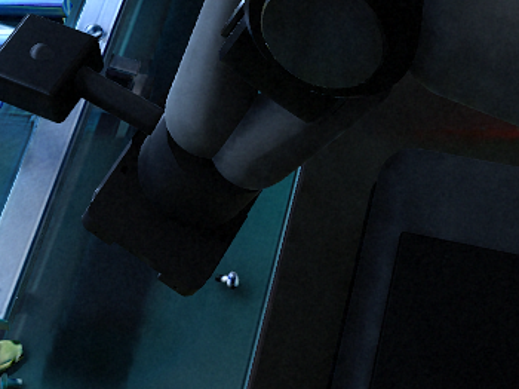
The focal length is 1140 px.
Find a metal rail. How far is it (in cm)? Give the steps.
Pixel: (15, 256)
Edge pixels: (6, 204), (50, 220)
Size in pixels = √((50 − 6)² + (220 − 204)²) = 47 px
Actual size ≈ 2.6 cm
Distance = focal length × actual size ÷ size in pixels = 1140 × 2.6 ÷ 47 = 63.1 cm
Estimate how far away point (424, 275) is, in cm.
122.7
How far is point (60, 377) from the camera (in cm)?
64.4
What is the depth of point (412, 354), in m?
1.18
